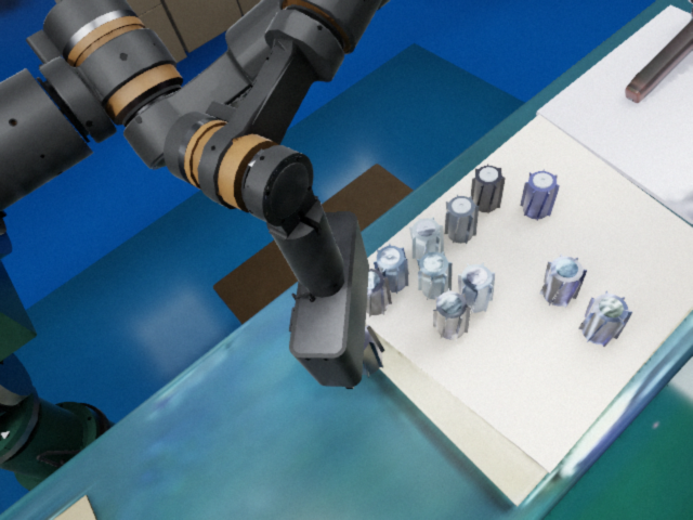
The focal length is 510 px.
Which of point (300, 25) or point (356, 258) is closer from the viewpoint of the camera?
point (300, 25)

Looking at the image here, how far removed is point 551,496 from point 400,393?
0.216m

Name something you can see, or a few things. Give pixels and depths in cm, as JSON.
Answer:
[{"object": "finned cylinder", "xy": [535, 205], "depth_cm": 77.0}, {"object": "cardboard", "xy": [471, 441], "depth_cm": 64.2}]

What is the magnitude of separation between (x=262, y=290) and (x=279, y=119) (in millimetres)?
857

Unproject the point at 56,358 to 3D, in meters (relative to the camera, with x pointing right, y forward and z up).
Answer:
(-0.973, 1.714, -0.329)

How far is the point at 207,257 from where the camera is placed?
1.841 meters

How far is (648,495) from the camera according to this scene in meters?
0.595

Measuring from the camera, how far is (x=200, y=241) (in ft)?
6.193

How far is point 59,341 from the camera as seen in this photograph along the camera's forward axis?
174.8cm

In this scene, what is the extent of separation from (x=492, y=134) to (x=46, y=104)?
2.340 feet

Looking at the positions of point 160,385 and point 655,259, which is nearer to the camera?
point 655,259

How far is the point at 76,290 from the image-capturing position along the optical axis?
1.857 meters

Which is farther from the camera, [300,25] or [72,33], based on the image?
[72,33]

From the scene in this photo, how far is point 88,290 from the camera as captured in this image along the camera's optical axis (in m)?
1.848

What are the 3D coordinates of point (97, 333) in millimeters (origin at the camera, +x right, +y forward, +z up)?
(-848, 1741, -249)

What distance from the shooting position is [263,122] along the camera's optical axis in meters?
0.344

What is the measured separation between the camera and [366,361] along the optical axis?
0.578 metres

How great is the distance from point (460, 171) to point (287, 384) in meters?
0.464
